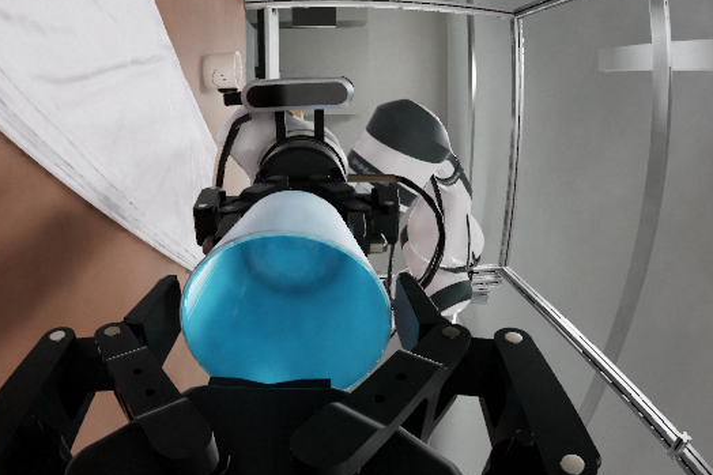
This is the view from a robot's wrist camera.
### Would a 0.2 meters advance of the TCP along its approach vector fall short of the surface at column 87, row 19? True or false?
true

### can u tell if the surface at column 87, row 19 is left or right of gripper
left

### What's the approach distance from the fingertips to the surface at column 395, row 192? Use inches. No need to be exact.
approx. 4 inches

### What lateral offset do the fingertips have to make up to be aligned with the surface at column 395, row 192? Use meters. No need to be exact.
0.06 meters to the right

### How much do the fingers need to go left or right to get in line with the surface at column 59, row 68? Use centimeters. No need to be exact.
24 centimeters to the left

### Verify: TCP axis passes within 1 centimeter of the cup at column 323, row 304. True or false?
false

